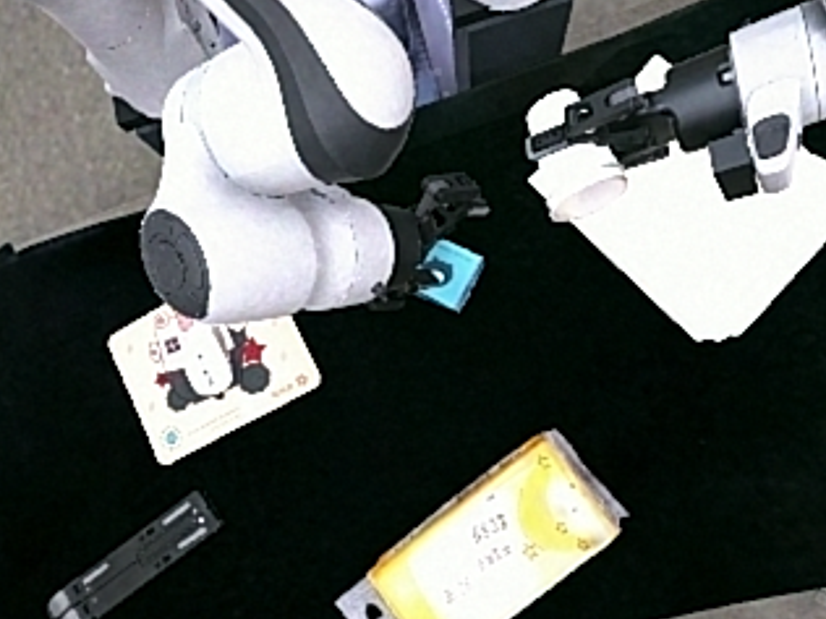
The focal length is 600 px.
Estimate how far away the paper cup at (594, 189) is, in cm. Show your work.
Physical size ≈ 7.5 cm
Edges: (551, 211), (624, 175)
Size in pixels = √((624 - 551)² + (211 - 175)²) = 81 px
Depth = focal length · physical size / size in pixels = 600 · 7.5 / 81 = 55.6 cm
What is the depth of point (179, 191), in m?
0.365
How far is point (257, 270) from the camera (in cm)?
37.5
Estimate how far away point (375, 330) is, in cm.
79.9
